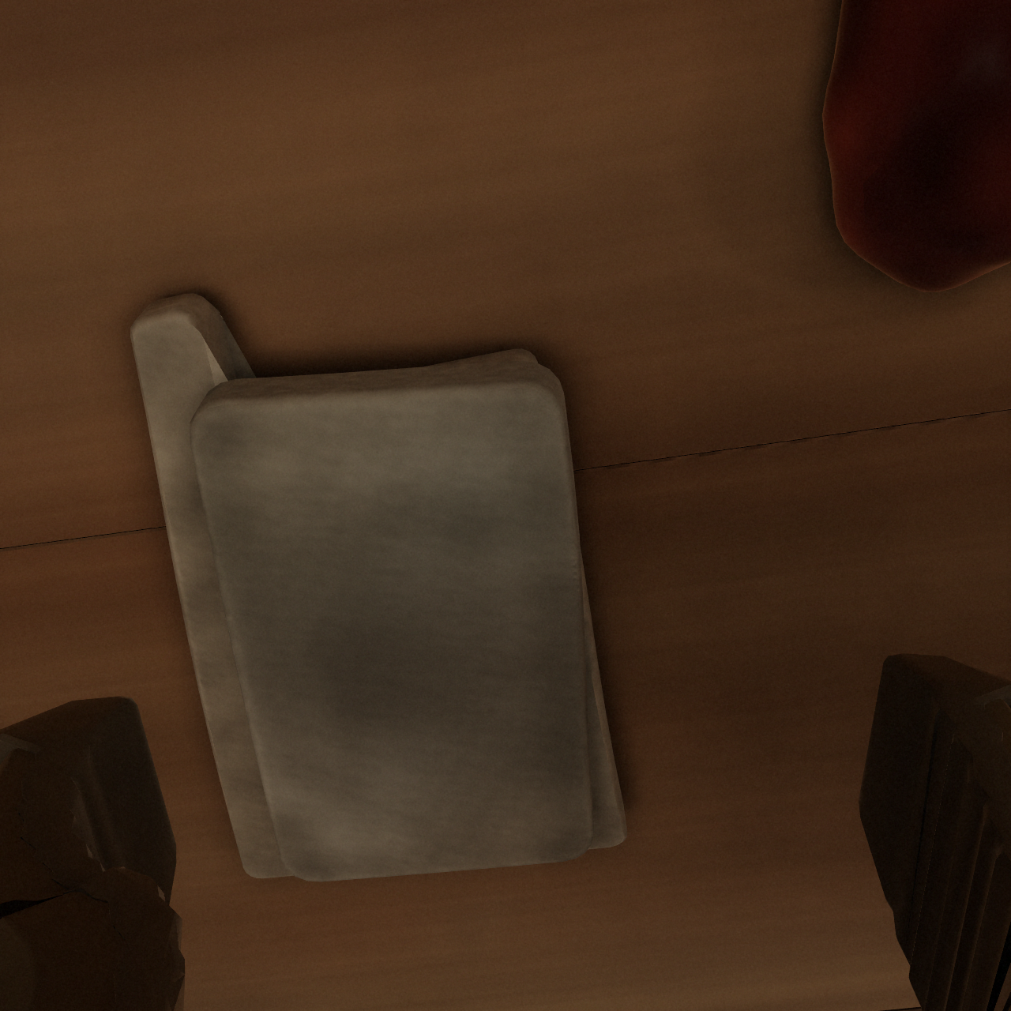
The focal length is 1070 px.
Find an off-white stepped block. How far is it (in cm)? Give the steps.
Position in the image: (421, 666)
Endpoints: (180, 605), (580, 547)
Apparent span = sqrt((580 - 180)**2 + (605 - 547)**2) = 404 px
Actual span ~ 6.8 cm
Depth = focal length * actual span / apparent span = 1070 * 6.8 / 404 = 18.0 cm
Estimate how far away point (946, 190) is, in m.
0.134
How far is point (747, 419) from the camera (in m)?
0.174
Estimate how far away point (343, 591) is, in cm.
16.6
